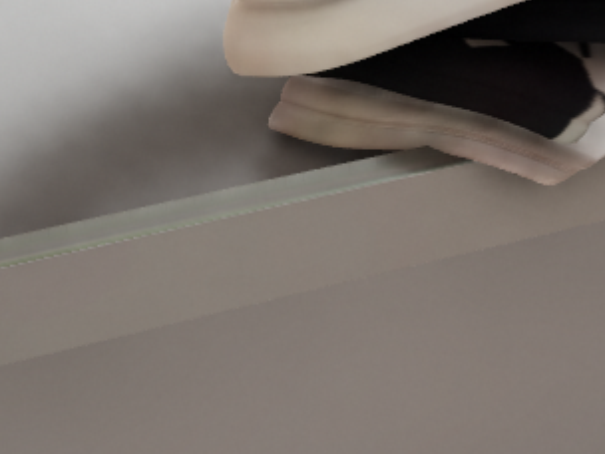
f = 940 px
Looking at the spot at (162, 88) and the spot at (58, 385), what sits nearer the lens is the spot at (58, 385).
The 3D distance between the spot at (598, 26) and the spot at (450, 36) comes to 48 millimetres.
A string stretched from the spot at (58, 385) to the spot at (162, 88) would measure 143 millimetres.
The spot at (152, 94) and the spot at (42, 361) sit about 136 millimetres from each other.
